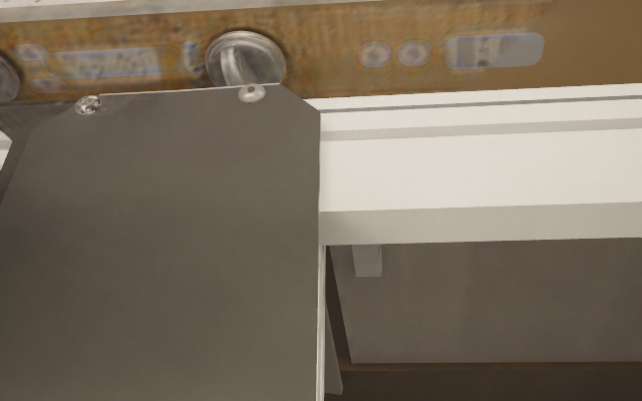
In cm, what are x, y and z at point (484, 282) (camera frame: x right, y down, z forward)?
(15.5, 7.8, 70.0)

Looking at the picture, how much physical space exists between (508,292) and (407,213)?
48.4 centimetres

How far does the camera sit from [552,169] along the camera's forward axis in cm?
26.2

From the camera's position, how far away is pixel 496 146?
0.272 m

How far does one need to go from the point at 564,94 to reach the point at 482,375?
0.609m

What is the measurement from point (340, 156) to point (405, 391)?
0.658 metres

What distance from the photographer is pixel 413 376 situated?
84.8 centimetres

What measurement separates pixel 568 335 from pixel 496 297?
112 millimetres

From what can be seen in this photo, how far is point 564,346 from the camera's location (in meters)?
0.789

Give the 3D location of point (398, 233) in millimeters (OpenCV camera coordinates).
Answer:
(28, 12, 268)

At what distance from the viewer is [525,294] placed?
71.3cm

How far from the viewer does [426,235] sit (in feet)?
0.881

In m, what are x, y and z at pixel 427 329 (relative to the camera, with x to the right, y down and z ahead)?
(0.113, 0.136, 0.774)

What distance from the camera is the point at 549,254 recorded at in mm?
660

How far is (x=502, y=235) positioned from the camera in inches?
10.49

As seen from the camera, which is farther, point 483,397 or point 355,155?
point 483,397

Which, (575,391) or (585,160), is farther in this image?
(575,391)

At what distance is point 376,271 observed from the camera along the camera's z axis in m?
0.633

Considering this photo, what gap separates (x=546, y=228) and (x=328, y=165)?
0.082 metres

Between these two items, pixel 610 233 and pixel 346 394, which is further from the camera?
pixel 346 394

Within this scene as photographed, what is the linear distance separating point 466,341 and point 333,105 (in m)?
0.551

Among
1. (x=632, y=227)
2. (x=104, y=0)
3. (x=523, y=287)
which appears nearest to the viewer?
(x=632, y=227)

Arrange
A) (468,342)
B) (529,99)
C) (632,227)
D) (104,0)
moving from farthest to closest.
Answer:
(468,342), (104,0), (529,99), (632,227)
